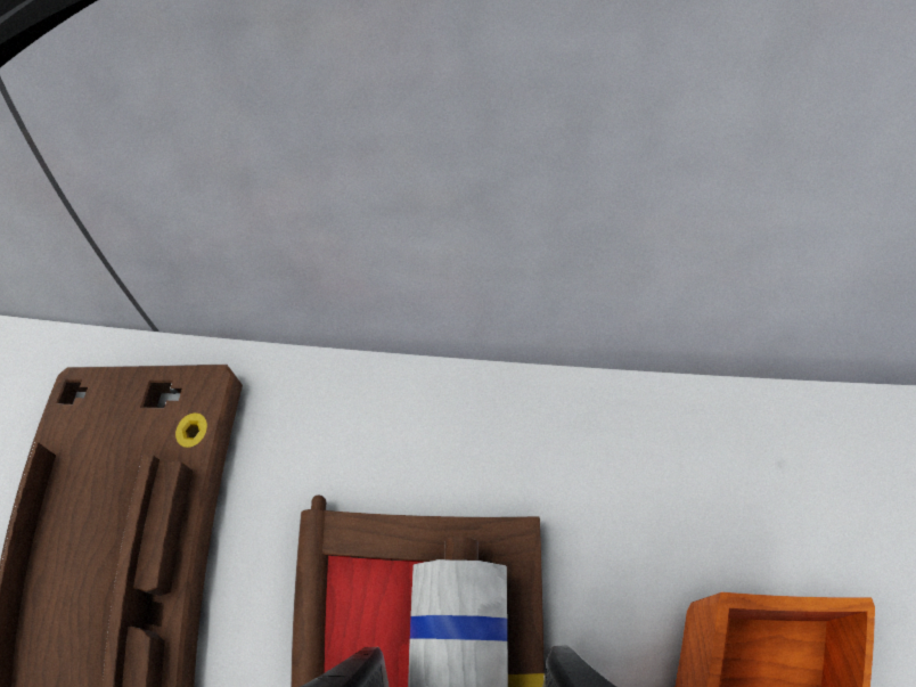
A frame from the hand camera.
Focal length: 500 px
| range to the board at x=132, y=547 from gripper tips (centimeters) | 11.0 |
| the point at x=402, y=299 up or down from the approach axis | up |
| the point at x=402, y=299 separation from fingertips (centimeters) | 12.0 |
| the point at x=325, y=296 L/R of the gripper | left |
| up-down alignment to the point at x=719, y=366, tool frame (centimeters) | 7.8 up |
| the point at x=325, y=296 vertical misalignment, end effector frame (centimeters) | 10.2 up |
